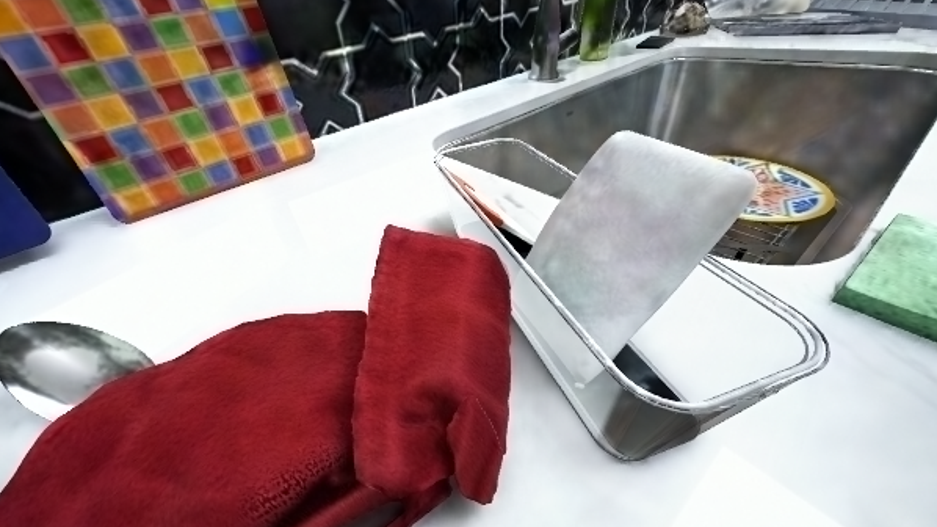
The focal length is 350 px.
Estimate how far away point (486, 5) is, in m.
0.613
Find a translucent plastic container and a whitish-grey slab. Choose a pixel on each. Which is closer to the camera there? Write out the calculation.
Translucent plastic container: pixel (735, 0), depth ≈ 84.2 cm
Whitish-grey slab: pixel (676, 201), depth ≈ 13.5 cm
Depths: 13.5 < 84.2
Closer to the camera: whitish-grey slab
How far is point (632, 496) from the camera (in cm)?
13.7
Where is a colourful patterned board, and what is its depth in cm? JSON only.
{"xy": [187, 94], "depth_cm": 37.7}
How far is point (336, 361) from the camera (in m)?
0.166
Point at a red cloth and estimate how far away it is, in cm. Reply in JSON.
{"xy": [259, 499], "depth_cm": 11.6}
